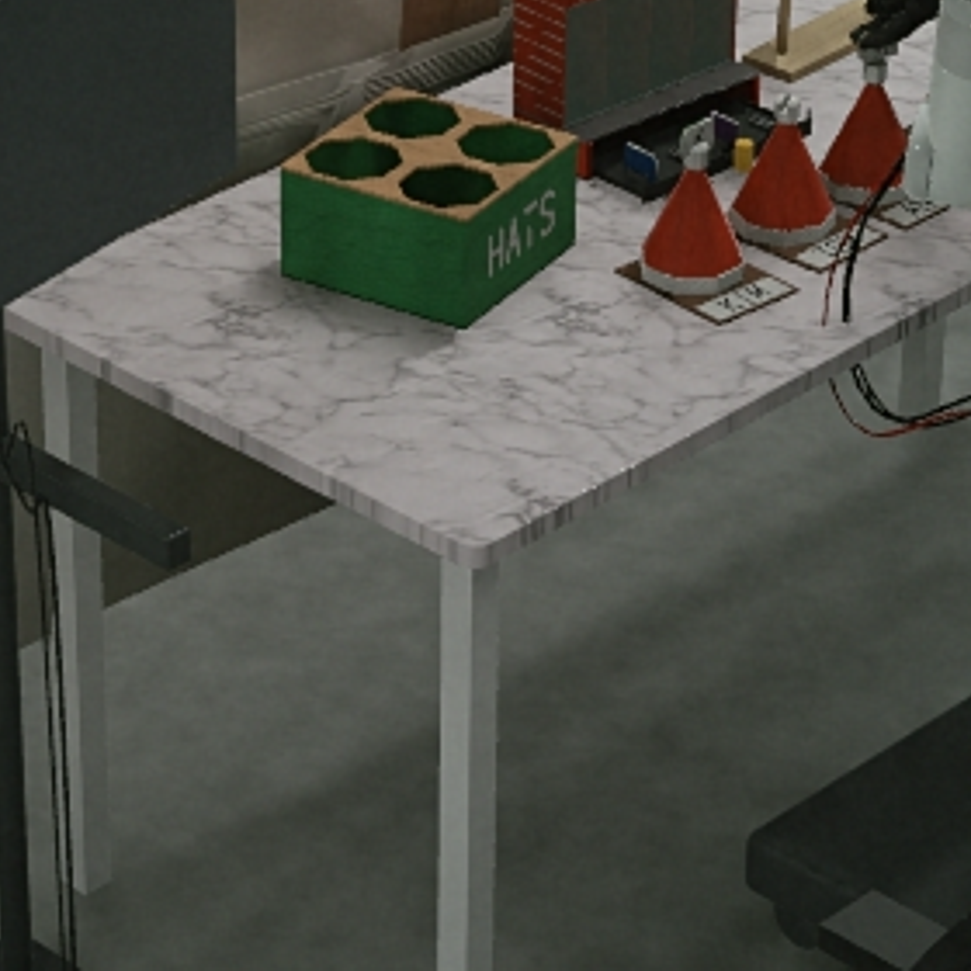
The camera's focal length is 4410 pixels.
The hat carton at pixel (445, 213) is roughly 1 foot across.
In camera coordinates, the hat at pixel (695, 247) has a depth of 15 feet.
